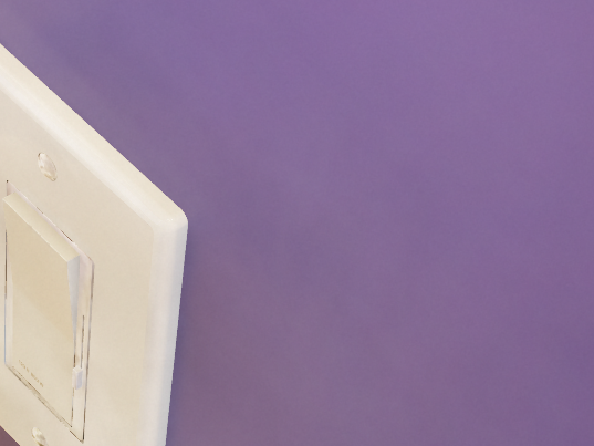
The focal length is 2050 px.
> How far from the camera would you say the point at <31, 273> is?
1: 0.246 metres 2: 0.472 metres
2
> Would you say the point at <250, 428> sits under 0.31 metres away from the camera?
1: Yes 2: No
2
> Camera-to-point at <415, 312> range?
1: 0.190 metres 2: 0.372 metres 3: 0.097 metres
2
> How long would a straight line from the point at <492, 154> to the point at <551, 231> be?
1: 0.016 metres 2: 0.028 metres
1
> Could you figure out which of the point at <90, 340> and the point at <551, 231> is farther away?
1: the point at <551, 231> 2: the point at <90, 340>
2
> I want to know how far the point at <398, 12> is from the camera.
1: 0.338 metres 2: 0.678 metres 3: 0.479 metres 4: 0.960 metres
1
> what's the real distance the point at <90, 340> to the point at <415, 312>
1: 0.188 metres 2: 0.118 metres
2
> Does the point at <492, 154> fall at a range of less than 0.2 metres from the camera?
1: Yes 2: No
2
